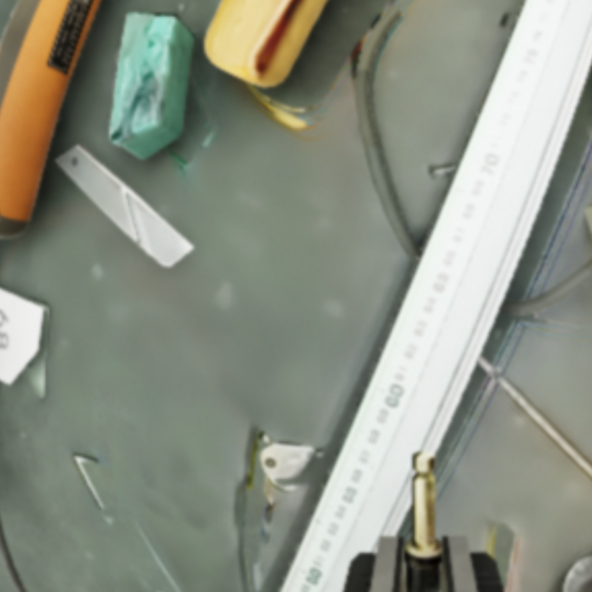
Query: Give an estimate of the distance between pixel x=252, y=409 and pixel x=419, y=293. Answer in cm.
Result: I get 9.8 centimeters.
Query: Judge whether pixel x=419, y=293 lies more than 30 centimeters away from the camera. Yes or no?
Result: No
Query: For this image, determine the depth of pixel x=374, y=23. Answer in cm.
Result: I'd say 21.7 centimeters.
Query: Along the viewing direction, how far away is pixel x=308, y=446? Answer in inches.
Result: The camera is 9.4 inches from pixel x=308, y=446.
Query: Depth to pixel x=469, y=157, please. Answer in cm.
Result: Somewhere near 19.2 centimeters.
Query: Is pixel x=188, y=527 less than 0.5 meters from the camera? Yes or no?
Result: Yes
